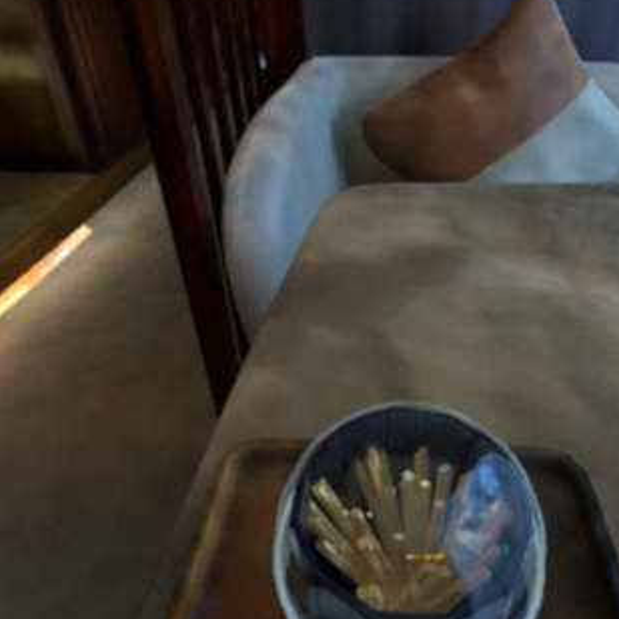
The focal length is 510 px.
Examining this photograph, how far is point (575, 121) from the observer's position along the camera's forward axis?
2.713 ft

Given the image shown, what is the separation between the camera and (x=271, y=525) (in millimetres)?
156

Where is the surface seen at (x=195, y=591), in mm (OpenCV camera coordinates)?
(-26, 71, 140)

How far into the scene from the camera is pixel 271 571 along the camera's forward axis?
0.477 ft

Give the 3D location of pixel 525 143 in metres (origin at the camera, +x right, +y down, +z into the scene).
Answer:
(0.389, -0.296, 0.835)

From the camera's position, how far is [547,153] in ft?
2.751

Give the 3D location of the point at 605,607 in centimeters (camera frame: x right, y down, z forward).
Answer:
(7.7, 7.6, 12.4)

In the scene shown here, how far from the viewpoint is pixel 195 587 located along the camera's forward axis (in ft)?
0.461

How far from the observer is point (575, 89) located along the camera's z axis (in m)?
0.823

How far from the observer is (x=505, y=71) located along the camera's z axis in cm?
82.1

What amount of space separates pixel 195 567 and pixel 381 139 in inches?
33.97

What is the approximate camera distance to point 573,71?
2.702 ft

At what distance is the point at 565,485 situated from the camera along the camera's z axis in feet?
0.501
